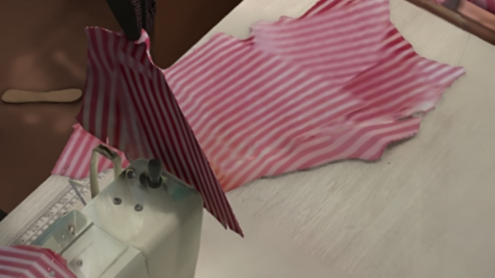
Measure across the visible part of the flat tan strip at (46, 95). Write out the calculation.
Actual size: about 14.1 cm
Endpoints: (2, 97), (81, 95)
Apparent size = sqrt((81 - 2)^2 + (97 - 95)^2) = 79 px
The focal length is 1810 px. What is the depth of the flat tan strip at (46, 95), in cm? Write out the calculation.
Distance from the camera = focal length * actual size / apparent size = 1810 * 14.1 / 79 = 323.1 cm
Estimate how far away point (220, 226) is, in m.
2.103
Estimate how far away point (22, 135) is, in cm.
317.3
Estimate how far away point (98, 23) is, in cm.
336.3
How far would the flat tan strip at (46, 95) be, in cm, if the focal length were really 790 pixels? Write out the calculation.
Distance from the camera = focal length * actual size / apparent size = 790 * 14.1 / 79 = 141.0 cm
